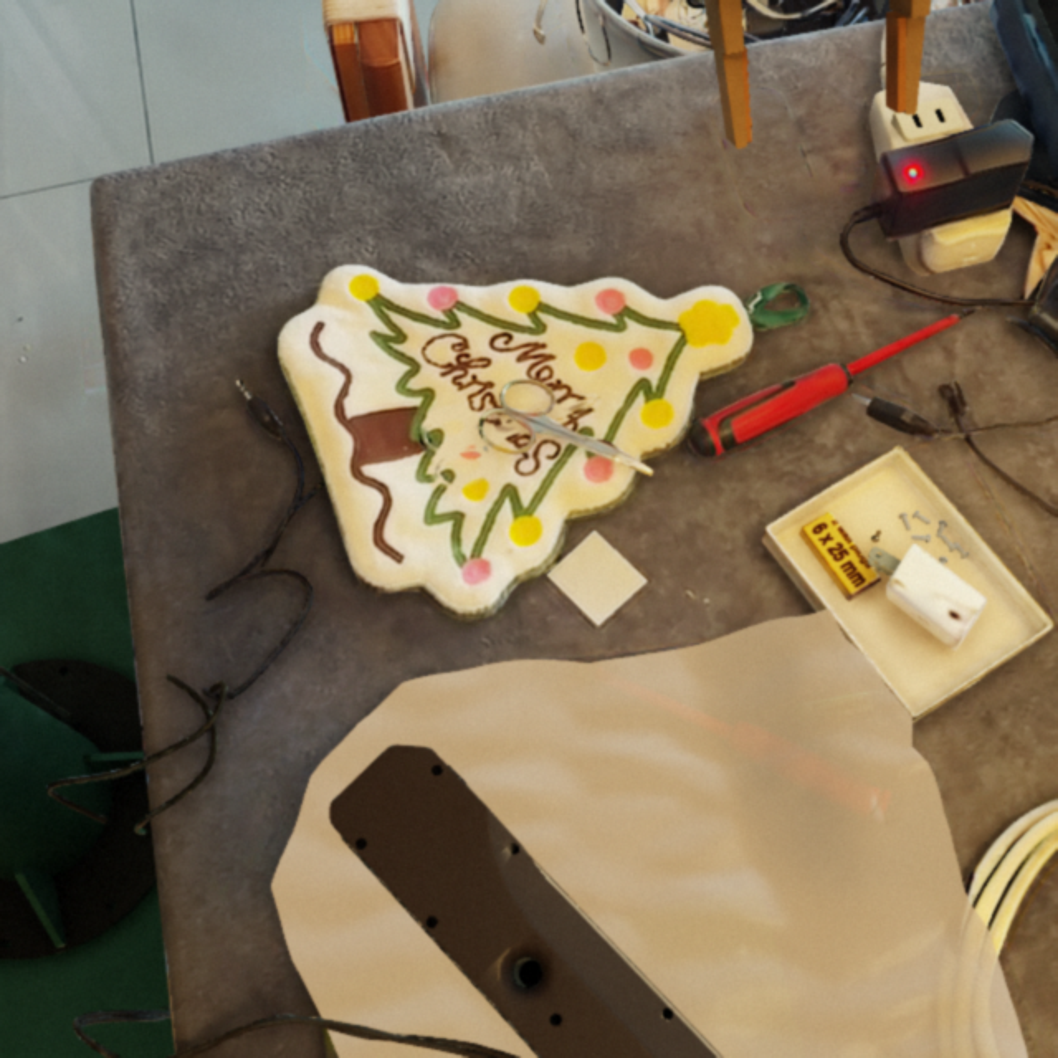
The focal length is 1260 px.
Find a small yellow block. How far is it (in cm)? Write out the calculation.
Pixel: (842, 549)
Edge pixels: (812, 520), (865, 591)
Apparent span = √((865 − 812)² + (591 − 520)²) = 89 px
Actual span ≈ 4.2 cm
Depth = focal length × actual span / apparent span = 1260 × 4.2 / 89 = 59.5 cm
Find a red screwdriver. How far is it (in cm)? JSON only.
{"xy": [739, 414], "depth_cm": 61.3}
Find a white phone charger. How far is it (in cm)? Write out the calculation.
Pixel: (956, 612)
Edge pixels: (872, 548), (971, 625)
Apparent span = √((971 − 872)² + (625 − 548)²) = 125 px
Actual span ≈ 5.5 cm
Depth = focal length × actual span / apparent span = 1260 × 5.5 / 125 = 55.4 cm
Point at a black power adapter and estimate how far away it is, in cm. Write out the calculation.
Pixel: (924, 197)
Edge pixels: (868, 201), (1029, 159)
Apparent span = √((1029 − 868)² + (201 − 159)²) = 166 px
Actual span ≈ 7.7 cm
Depth = focal length × actual span / apparent span = 1260 × 7.7 / 166 = 58.4 cm
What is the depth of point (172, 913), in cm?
55.1
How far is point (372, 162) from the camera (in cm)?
70.1
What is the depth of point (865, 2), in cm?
94.5
